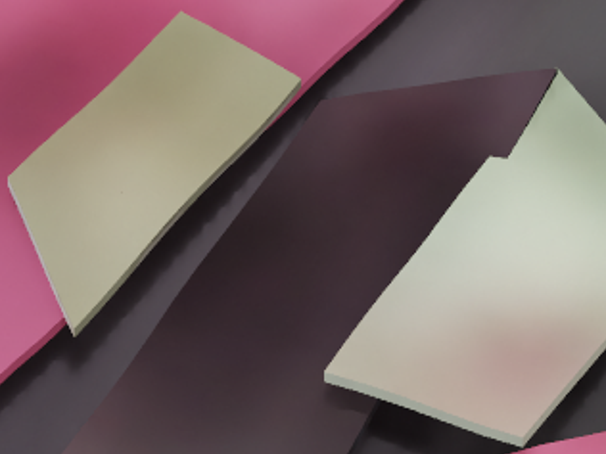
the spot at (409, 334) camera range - 50.1 cm
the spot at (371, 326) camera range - 50.2 cm
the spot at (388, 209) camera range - 52.3 cm
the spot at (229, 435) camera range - 49.5 cm
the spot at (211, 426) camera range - 49.7 cm
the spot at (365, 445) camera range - 49.9 cm
